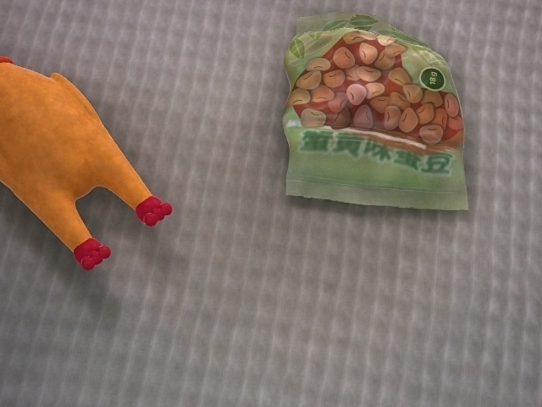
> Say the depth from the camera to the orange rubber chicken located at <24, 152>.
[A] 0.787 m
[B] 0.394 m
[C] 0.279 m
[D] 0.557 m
B
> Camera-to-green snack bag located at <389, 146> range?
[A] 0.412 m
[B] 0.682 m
A
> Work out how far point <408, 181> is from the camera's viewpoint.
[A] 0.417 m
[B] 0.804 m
A
